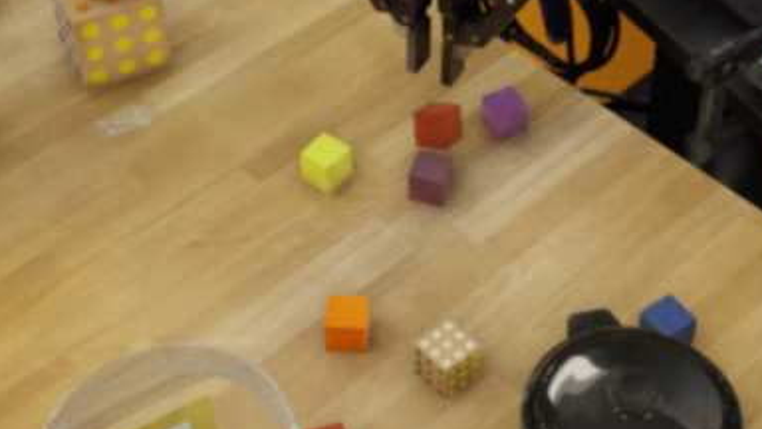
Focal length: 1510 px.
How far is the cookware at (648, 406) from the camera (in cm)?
84.3
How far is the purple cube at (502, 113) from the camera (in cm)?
116.4
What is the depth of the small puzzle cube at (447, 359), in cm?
96.1
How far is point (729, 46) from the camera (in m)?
1.049
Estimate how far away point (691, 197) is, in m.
1.057
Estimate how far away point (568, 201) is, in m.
1.056
